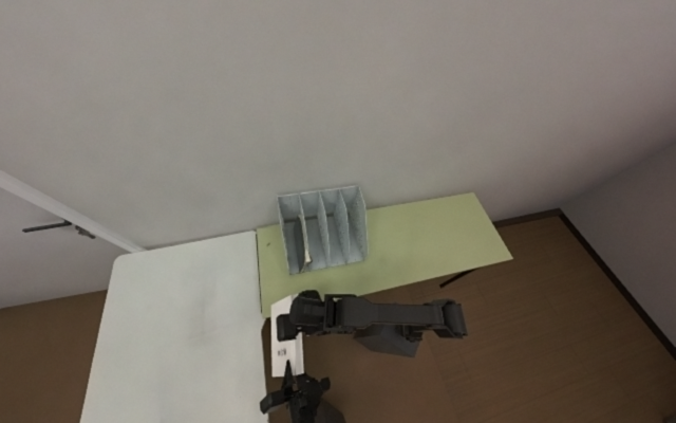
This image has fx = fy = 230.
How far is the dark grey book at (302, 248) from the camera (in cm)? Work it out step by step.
Real size ≈ 21.8 cm
Edge pixels: (298, 215), (305, 267)
Size in the image = √((305 − 298)² + (267 − 215)²) = 52 px
Distance = focal length × real size ÷ size in the image = 230 × 21.8 ÷ 52 = 96.4 cm
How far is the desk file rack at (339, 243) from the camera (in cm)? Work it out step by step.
Real size ≈ 36.9 cm
Edge pixels: (282, 235), (366, 224)
Size in the image = √((366 − 282)² + (235 − 224)²) = 85 px
Distance = focal length × real size ÷ size in the image = 230 × 36.9 ÷ 85 = 99.8 cm
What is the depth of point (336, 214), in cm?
107.4
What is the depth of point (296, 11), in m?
0.426
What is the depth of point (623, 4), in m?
0.570
